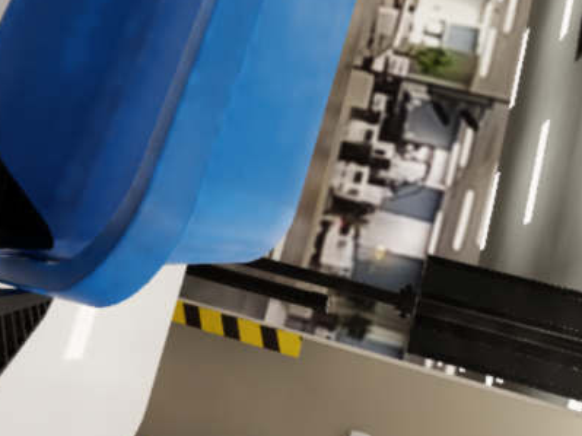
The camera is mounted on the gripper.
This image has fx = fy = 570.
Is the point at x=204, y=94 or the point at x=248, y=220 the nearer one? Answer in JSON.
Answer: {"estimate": "point at x=204, y=94"}
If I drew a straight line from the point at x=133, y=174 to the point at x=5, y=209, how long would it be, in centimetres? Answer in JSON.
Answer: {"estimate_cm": 13.7}
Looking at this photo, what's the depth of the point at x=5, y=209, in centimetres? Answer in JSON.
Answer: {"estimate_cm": 14.5}
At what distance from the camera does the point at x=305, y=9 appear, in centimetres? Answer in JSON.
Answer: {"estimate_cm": 17.9}
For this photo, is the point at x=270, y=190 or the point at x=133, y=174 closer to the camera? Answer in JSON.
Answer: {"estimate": "point at x=270, y=190"}
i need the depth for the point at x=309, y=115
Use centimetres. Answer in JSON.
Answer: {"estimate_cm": 19.3}
